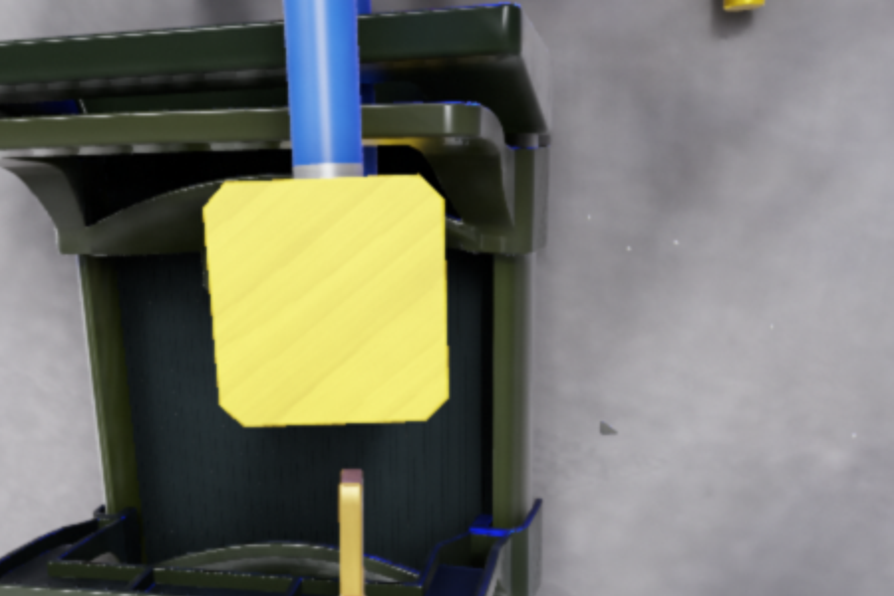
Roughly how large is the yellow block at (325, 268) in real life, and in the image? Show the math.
Physical size ~ 2.6 cm
Opposite edges: (322, 178), (332, 423)
Size in the image = sqrt((332 - 322)**2 + (423 - 178)**2) = 245 px
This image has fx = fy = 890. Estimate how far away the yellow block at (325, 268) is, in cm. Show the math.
Depth = focal length * physical size / size in the image = 890 * 2.6 / 245 = 9.4 cm
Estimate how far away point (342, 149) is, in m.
0.098
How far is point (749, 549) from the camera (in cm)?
21.7
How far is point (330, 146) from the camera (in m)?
0.098
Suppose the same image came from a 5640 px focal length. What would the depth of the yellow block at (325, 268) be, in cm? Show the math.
Depth = focal length * physical size / size in the image = 5640 * 2.6 / 245 = 59.9 cm
